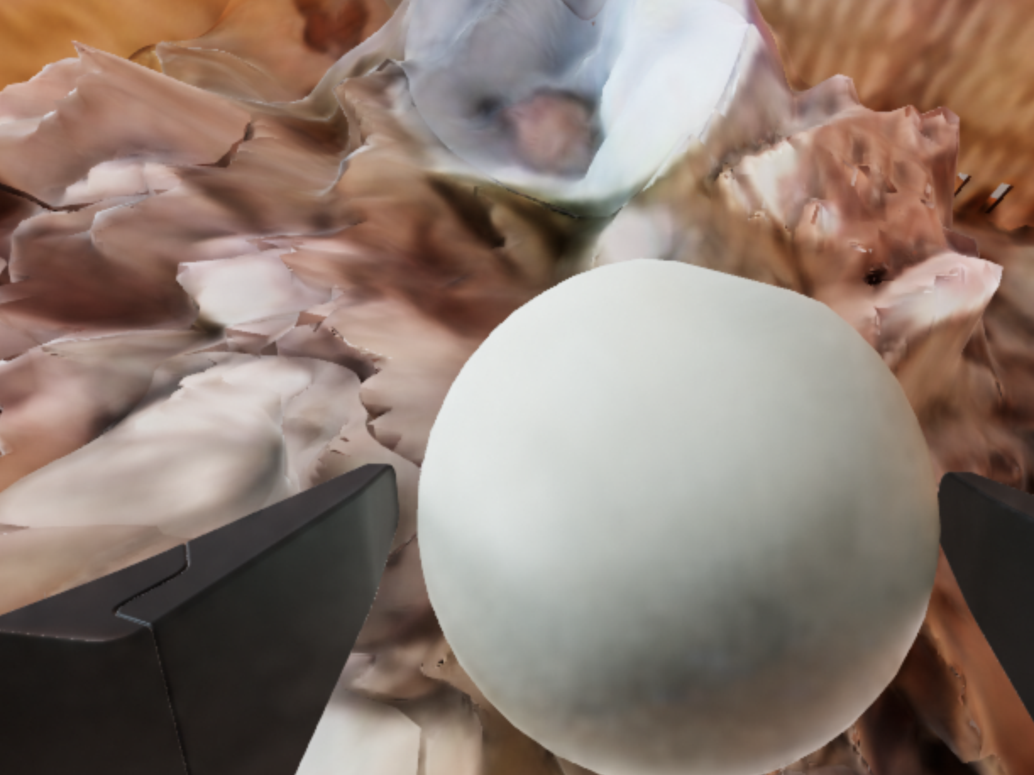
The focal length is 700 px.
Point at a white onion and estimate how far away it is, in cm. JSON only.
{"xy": [708, 562], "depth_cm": 7.2}
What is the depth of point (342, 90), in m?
0.173
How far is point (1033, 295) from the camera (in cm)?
22.9
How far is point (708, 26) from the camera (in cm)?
16.4
